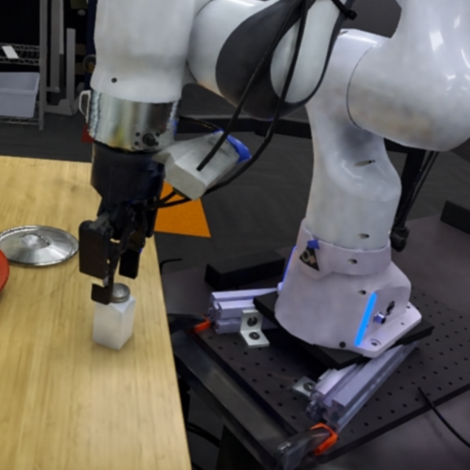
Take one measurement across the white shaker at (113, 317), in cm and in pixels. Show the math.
Physical size ≈ 7.4 cm
Edges: (110, 347), (117, 283)
Size in the image = √((117 - 110)² + (347 - 283)²) = 64 px
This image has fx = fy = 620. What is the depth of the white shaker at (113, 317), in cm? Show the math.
Distance = focal length · physical size / size in the image = 620 · 7.4 / 64 = 71.7 cm
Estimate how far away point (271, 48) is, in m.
0.50
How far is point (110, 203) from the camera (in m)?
0.61
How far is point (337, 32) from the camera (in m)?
0.56
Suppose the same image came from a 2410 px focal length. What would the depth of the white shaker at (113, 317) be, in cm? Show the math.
Distance = focal length · physical size / size in the image = 2410 · 7.4 / 64 = 278.7 cm
